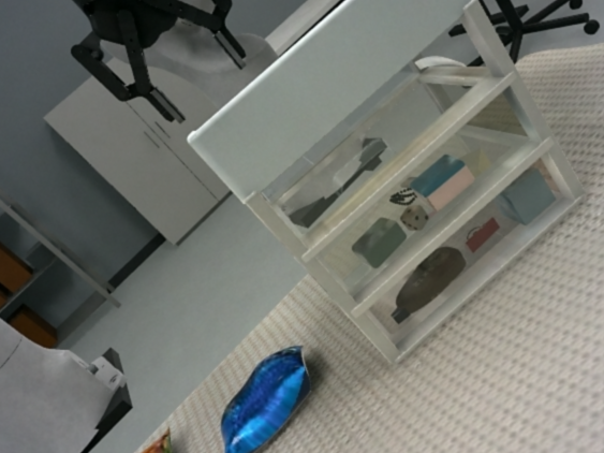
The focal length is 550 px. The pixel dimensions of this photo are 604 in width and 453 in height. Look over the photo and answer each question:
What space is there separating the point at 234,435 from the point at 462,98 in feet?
1.100

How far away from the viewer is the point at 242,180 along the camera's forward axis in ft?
1.226

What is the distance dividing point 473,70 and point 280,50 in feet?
6.748

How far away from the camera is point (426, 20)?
1.231 feet

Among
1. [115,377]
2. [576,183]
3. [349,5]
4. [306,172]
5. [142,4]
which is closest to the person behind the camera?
[349,5]

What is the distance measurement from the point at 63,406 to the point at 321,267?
0.463 metres

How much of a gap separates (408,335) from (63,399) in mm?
470

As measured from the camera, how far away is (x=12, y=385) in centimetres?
65.9

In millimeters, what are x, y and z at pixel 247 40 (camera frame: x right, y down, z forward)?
(-71, -243, 727)

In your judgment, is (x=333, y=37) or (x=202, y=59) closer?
(x=333, y=37)

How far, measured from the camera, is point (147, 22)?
18.80 inches

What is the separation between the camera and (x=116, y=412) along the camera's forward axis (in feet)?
2.310

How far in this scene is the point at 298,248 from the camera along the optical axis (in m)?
0.395

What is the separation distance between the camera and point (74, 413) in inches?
27.23

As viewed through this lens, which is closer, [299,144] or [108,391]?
[299,144]

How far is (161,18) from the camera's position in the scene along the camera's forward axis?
1.572ft

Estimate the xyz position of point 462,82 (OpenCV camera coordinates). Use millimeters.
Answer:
(132, -118, 452)
